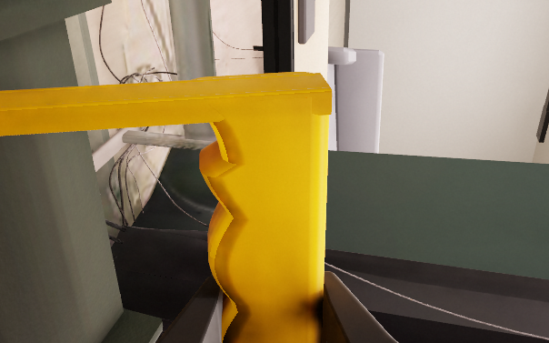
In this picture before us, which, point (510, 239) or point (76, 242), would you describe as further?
point (510, 239)

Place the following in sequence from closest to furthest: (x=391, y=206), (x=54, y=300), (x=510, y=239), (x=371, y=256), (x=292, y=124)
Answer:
(x=292, y=124)
(x=54, y=300)
(x=371, y=256)
(x=510, y=239)
(x=391, y=206)

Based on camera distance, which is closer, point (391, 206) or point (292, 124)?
point (292, 124)

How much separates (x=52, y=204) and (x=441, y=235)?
1892 millimetres

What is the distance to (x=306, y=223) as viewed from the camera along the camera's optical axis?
0.092 m

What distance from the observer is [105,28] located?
1794mm

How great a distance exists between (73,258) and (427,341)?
155.1 centimetres

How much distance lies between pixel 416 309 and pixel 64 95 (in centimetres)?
165.5

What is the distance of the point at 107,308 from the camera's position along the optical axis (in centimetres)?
18.3

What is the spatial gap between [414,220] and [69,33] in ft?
4.480

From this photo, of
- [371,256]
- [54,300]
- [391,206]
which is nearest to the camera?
[54,300]

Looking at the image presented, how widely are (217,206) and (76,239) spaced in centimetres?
8.1

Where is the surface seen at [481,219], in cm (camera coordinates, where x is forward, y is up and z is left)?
(193.5, -17.9, -76.6)

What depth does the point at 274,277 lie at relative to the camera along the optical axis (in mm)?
96

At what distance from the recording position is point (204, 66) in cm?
170.8

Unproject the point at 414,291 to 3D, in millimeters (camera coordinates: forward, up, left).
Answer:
(1620, -373, -434)

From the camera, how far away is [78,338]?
0.550 ft

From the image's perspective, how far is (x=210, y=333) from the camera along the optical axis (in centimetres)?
8.8

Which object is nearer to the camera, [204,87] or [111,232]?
[204,87]

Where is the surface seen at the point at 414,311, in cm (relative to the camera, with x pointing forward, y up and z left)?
(160.6, -43.2, -43.0)

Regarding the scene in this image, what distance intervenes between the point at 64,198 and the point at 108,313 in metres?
0.053

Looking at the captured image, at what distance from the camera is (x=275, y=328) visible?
4.03 inches

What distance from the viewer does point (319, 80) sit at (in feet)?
0.280
